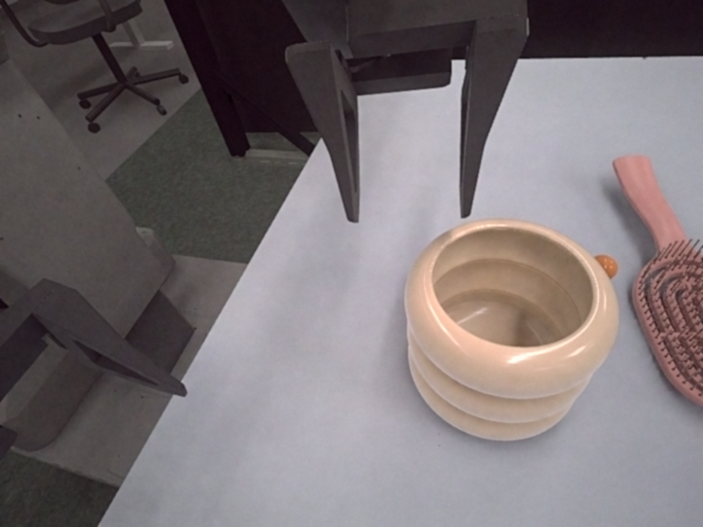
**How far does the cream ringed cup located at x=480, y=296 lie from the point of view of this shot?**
11.4 inches

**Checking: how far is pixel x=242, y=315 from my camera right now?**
12.9 inches

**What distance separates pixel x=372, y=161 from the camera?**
17.3 inches

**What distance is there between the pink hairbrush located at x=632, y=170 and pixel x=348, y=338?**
11.0 inches

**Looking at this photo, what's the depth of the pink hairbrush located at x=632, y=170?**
13.2 inches

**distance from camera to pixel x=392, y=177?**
16.4 inches

